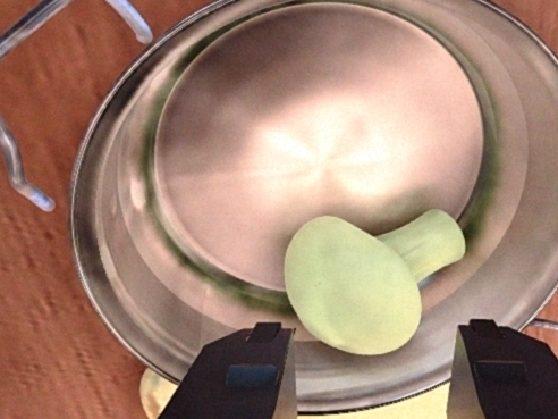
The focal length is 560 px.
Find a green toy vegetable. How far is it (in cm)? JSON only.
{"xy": [324, 288], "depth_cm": 11.7}
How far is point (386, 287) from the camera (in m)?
0.11
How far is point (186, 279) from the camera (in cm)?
13.2
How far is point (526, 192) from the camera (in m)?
0.13
